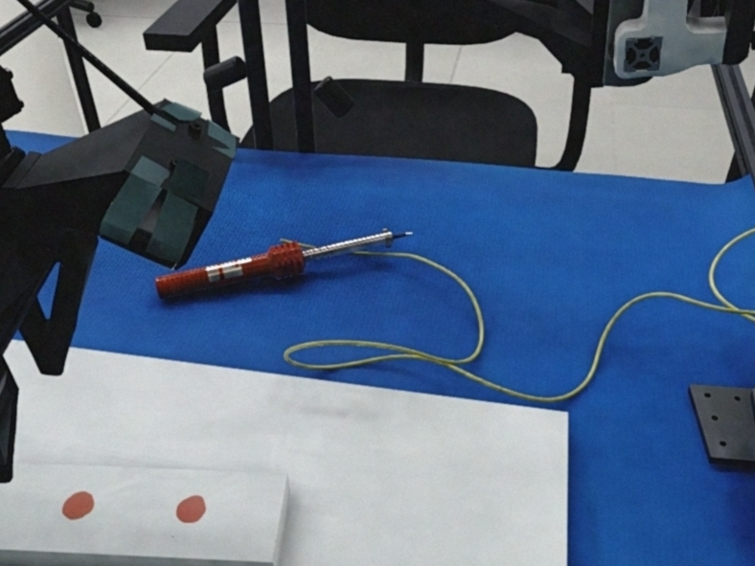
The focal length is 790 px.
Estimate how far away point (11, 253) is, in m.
0.301
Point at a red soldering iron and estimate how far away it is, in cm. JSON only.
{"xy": [226, 274], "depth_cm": 59.5}
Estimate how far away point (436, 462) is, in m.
0.453
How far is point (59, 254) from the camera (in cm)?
37.8
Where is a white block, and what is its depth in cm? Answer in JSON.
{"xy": [234, 515], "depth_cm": 41.1}
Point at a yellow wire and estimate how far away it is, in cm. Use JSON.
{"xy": [726, 304], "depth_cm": 53.1}
